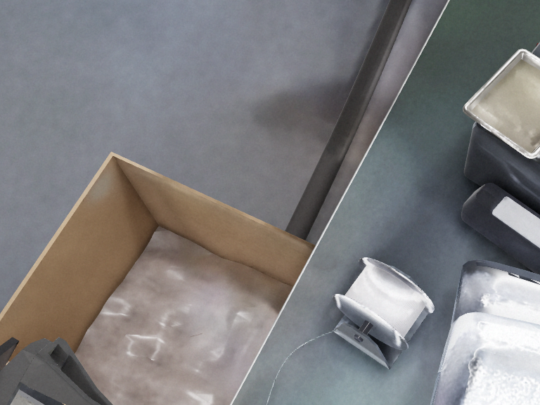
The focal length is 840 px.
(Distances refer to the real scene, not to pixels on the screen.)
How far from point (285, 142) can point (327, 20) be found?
11.45 inches

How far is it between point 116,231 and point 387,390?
60.4 cm

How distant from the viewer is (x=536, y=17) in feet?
2.733

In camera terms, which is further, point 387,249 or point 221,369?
point 221,369

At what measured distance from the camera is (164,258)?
129.2 centimetres

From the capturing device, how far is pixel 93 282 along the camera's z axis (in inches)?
47.82

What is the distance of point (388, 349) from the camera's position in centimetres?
72.0

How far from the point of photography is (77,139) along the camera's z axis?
5.627 ft

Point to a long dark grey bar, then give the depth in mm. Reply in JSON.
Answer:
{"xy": [361, 90], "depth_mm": 1627}

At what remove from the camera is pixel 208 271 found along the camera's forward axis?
1.277m

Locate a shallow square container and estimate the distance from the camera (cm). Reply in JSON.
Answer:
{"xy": [526, 115], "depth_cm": 67.4}

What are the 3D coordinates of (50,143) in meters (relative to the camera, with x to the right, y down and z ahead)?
(-0.452, -0.121, 1.720)

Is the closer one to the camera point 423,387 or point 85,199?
point 423,387

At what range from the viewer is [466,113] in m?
0.674

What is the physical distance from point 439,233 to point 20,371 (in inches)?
15.39

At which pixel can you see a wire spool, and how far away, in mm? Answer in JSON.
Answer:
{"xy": [380, 299], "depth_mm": 665}

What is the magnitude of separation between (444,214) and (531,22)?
221 mm

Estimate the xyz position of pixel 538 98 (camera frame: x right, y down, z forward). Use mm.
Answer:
(212, -83, 678)

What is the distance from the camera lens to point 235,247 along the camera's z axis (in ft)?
3.959

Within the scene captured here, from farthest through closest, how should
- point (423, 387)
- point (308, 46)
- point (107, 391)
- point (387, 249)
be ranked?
point (308, 46) > point (107, 391) > point (387, 249) > point (423, 387)
